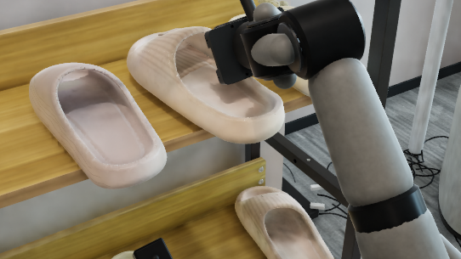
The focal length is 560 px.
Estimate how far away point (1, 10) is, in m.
0.779
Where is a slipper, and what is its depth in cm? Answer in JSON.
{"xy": [90, 112], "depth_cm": 67.4}
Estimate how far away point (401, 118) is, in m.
2.228
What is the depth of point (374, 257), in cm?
47.2
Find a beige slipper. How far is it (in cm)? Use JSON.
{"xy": [229, 114], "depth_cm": 64.0}
